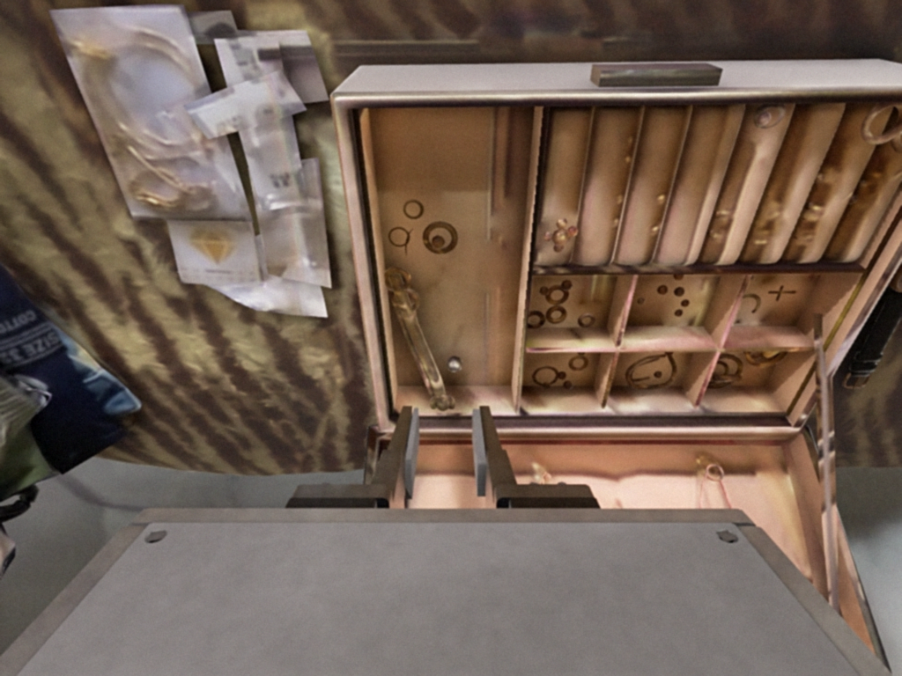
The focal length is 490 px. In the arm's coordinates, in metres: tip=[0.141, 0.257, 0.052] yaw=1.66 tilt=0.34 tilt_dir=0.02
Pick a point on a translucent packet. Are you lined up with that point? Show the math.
Translucent packet: pixel (280, 171)
Going straight down, the gripper lands at: (448, 365)
Error right in the picture ≈ -0.072 m
Error up in the picture ≈ 0.087 m
Picture right, in the arm's axes = (cos(yaw), sin(yaw)) = (cos(1.66), sin(1.66)) = (-0.089, 0.996)
Picture up, in the arm's axes = (-sin(yaw), cos(yaw)) = (-0.996, -0.089)
Move = error right * picture right + error up * picture up = -0.072 * (-0.089, 0.996) + 0.087 * (-0.996, -0.089) = (-0.080, -0.079) m
Target = tip + move = (0.141, 0.257) + (-0.080, -0.079) = (0.061, 0.178) m
Distance to move = sqrt((-0.080)^2 + (-0.079)^2) = 0.112 m
Lined up (within 0.02 m)? 0.112 >= 0.02, so no
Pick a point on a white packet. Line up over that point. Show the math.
White packet: pixel (275, 293)
Going straight down, the gripper lands at: (448, 365)
Error right in the picture ≈ -0.089 m
Error up in the picture ≈ 0.023 m
Picture right, in the arm's axes = (cos(yaw), sin(yaw)) = (cos(1.66), sin(1.66)) = (-0.089, 0.996)
Picture up, in the arm's axes = (-sin(yaw), cos(yaw)) = (-0.996, -0.089)
Move = error right * picture right + error up * picture up = -0.089 * (-0.089, 0.996) + 0.023 * (-0.996, -0.089) = (-0.015, -0.091) m
Target = tip + move = (0.141, 0.257) + (-0.015, -0.091) = (0.126, 0.166) m
Distance to move = sqrt((-0.015)^2 + (-0.091)^2) = 0.092 m
Already lined up (within 0.02 m)? 0.092 >= 0.02, so no
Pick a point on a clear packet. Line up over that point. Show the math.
Clear packet: pixel (291, 227)
Going straight down, the gripper lands at: (448, 365)
Error right in the picture ≈ -0.073 m
Error up in the picture ≈ 0.061 m
Picture right, in the arm's axes = (cos(yaw), sin(yaw)) = (cos(1.66), sin(1.66)) = (-0.089, 0.996)
Picture up, in the arm's axes = (-sin(yaw), cos(yaw)) = (-0.996, -0.089)
Move = error right * picture right + error up * picture up = -0.073 * (-0.089, 0.996) + 0.061 * (-0.996, -0.089) = (-0.054, -0.078) m
Target = tip + move = (0.141, 0.257) + (-0.054, -0.078) = (0.087, 0.179) m
Distance to move = sqrt((-0.054)^2 + (-0.078)^2) = 0.095 m
Already lined up (within 0.02 m)? 0.095 >= 0.02, so no
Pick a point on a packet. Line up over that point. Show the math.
Packet: pixel (229, 255)
Going straight down, the gripper lands at: (448, 365)
Error right in the picture ≈ -0.105 m
Error up in the picture ≈ 0.046 m
Picture right, in the arm's axes = (cos(yaw), sin(yaw)) = (cos(1.66), sin(1.66)) = (-0.089, 0.996)
Picture up, in the arm's axes = (-sin(yaw), cos(yaw)) = (-0.996, -0.089)
Move = error right * picture right + error up * picture up = -0.105 * (-0.089, 0.996) + 0.046 * (-0.996, -0.089) = (-0.036, -0.109) m
Target = tip + move = (0.141, 0.257) + (-0.036, -0.109) = (0.105, 0.148) m
Distance to move = sqrt((-0.036)^2 + (-0.109)^2) = 0.115 m
Already lined up (within 0.02 m)? 0.115 >= 0.02, so no
